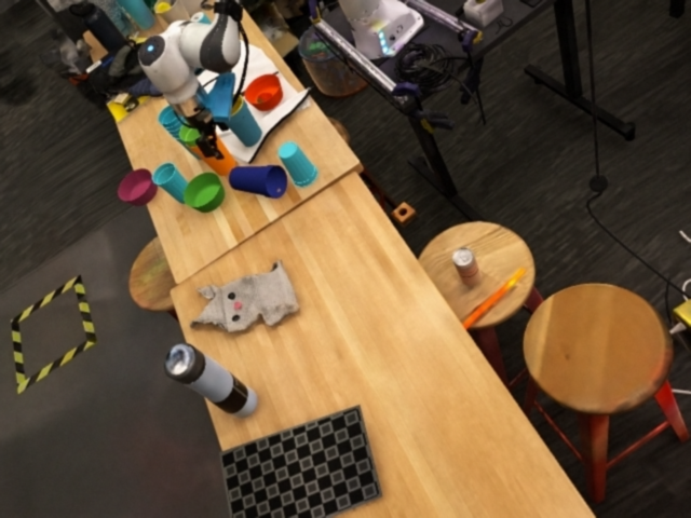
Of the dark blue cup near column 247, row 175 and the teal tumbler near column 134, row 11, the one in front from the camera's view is the dark blue cup.
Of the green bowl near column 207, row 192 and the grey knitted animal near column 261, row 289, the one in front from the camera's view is the grey knitted animal.
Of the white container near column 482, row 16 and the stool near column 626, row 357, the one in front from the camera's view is the stool.
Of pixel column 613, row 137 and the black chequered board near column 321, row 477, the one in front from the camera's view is the black chequered board near column 321, row 477.
